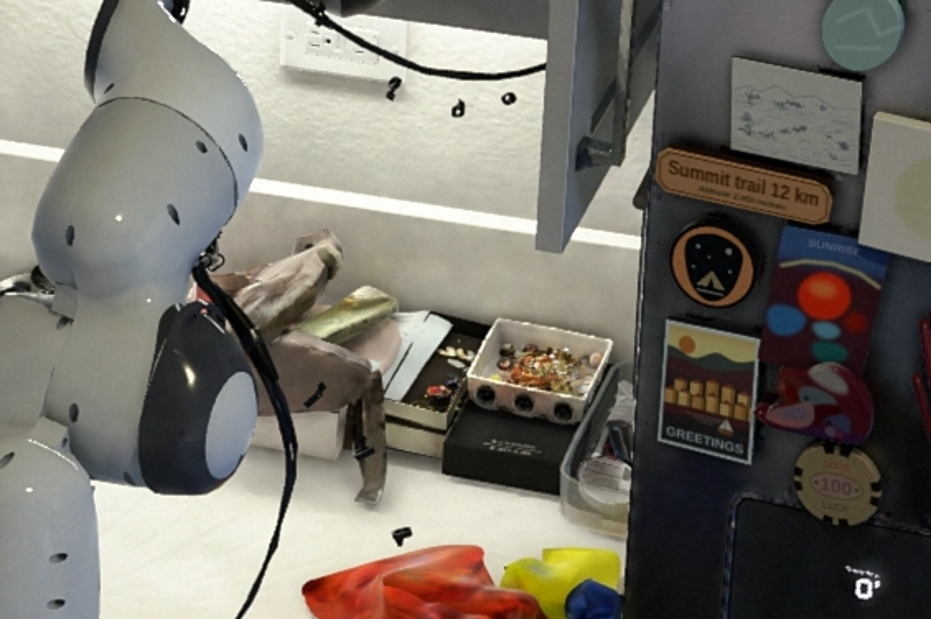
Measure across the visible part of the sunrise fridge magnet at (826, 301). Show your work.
Actual size ≈ 6.8 cm
Edges: (771, 291), (877, 312)
Apparent size = √((877 − 771)² + (312 − 291)²) = 108 px
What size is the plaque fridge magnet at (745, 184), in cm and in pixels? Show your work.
Actual size ≈ 11.3 cm
Edges: (657, 164), (833, 204)
Apparent size = √((833 − 657)² + (204 − 164)²) = 180 px
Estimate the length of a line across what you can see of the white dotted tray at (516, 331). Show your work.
Actual size ≈ 11.1 cm
Edges: (474, 359), (598, 384)
Apparent size = √((598 − 474)² + (384 − 359)²) = 126 px
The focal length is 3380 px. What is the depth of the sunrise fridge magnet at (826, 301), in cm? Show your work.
Distance = focal length × actual size / apparent size = 3380 × 6.8 / 108 = 212.8 cm
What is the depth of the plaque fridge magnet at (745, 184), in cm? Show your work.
Distance = focal length × actual size / apparent size = 3380 × 11.3 / 180 = 212.2 cm
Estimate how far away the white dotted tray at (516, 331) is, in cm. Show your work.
Distance = focal length × actual size / apparent size = 3380 × 11.1 / 126 = 297.8 cm
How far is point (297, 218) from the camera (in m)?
3.047
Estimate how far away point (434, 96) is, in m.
2.970
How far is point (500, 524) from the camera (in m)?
2.882
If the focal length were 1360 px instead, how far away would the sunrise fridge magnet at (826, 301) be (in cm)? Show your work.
Distance = focal length × actual size / apparent size = 1360 × 6.8 / 108 = 85.6 cm
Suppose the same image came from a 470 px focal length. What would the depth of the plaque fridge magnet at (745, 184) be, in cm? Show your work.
Distance = focal length × actual size / apparent size = 470 × 11.3 / 180 = 29.5 cm
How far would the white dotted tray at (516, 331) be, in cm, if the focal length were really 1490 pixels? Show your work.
Distance = focal length × actual size / apparent size = 1490 × 11.1 / 126 = 131.3 cm
